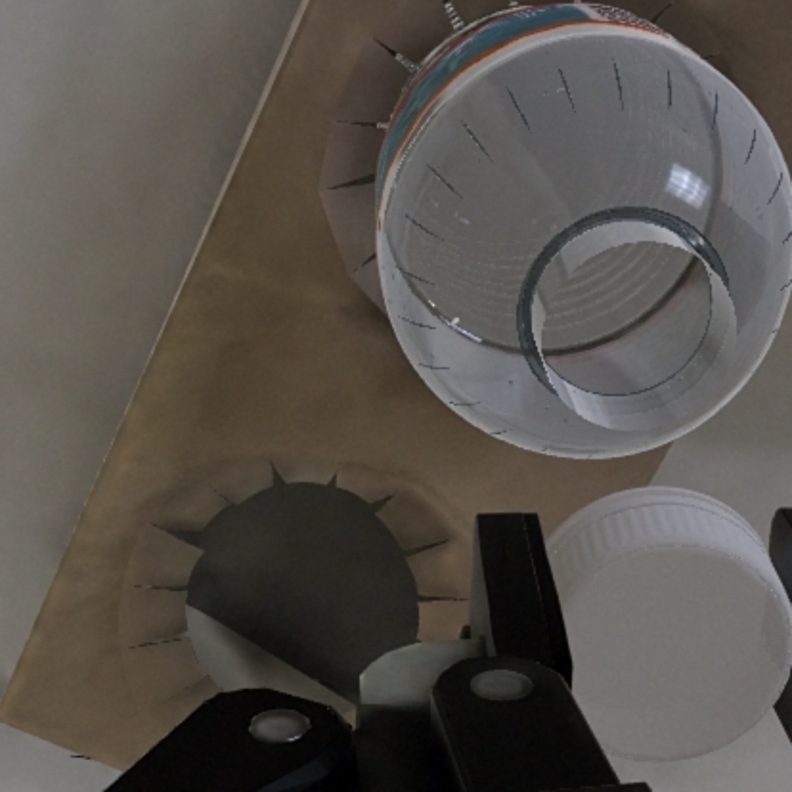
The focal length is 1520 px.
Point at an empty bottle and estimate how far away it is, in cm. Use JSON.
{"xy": [548, 297], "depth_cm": 19.1}
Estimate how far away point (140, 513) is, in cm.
32.9
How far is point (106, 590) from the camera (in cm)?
33.5
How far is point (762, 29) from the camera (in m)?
0.292
